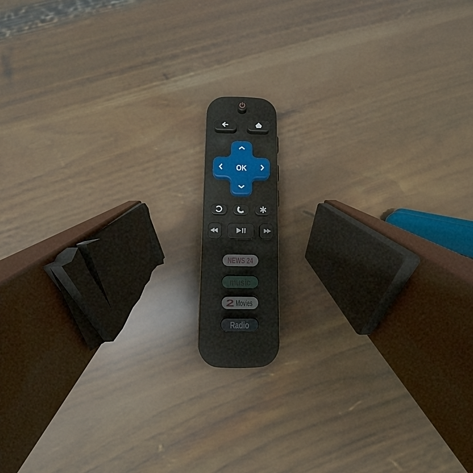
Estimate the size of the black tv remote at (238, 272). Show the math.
True span ≈ 13.6 cm
Edge pixels: (238, 96), (238, 368)
Apparent span = 368 - 96 = 272 px
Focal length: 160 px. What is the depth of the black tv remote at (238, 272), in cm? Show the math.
Depth = focal length × true span / apparent span = 160 × 13.6 / 272 = 8.0 cm
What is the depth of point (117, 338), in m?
0.092
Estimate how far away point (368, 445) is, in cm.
9.0
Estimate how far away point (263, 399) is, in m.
0.091
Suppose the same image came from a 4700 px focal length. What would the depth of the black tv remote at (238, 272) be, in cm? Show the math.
Depth = focal length × true span / apparent span = 4700 × 13.6 / 272 = 235.0 cm
